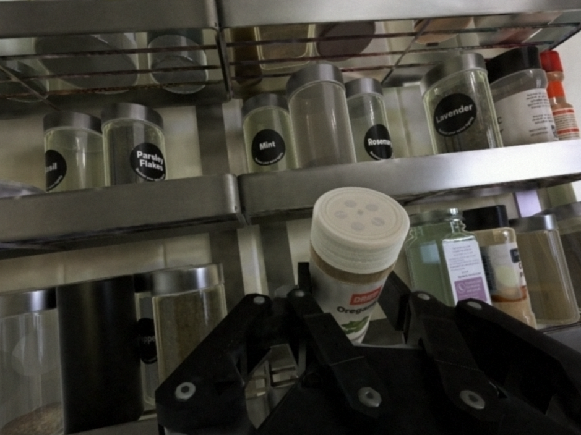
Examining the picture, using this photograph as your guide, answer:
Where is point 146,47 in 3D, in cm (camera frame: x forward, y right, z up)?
(25.4, -14.4, 16.9)

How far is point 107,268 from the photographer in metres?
0.218

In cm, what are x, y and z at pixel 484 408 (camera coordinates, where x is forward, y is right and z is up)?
(6.2, 4.6, -4.5)

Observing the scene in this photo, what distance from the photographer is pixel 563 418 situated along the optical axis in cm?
7.4

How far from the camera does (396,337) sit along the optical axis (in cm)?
23.9

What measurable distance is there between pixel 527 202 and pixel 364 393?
31.7 cm

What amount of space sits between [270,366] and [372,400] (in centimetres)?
17.7

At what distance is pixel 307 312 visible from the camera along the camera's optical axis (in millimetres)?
105

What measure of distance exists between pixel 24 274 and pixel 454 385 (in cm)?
30.1

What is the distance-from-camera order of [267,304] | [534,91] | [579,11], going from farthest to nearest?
[579,11] > [534,91] > [267,304]

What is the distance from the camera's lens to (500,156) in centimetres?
18.5

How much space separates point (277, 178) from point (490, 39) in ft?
0.803

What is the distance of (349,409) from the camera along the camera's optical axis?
0.062 metres

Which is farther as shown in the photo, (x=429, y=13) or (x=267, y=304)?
(x=429, y=13)

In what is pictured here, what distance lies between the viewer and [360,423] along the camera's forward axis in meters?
0.061

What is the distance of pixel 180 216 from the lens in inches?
5.83
